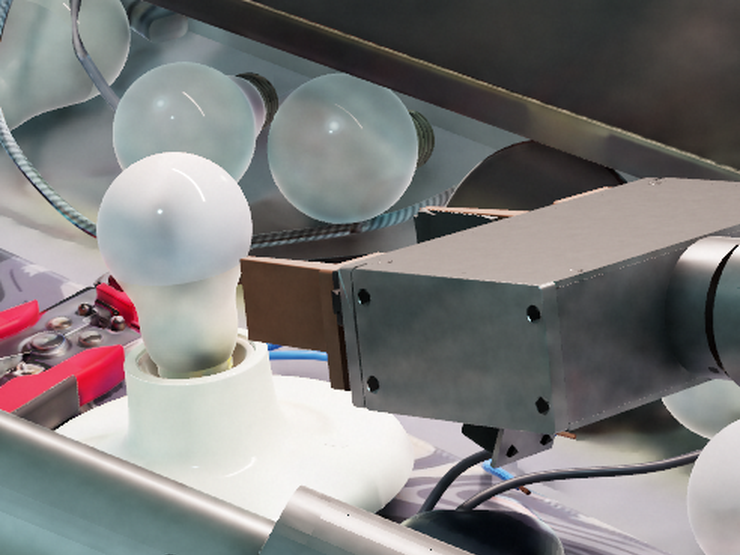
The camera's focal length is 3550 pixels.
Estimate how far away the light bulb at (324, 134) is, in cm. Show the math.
True size: about 6.0 cm
Edges: (282, 103), (403, 193)
Apparent size = sqrt((403 - 282)^2 + (193 - 103)^2) = 151 px
Depth = focal length * true size / apparent size = 3550 * 6.0 / 151 = 141.1 cm
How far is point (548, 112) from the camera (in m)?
1.281
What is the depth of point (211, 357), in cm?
121.2
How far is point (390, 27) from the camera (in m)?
1.328
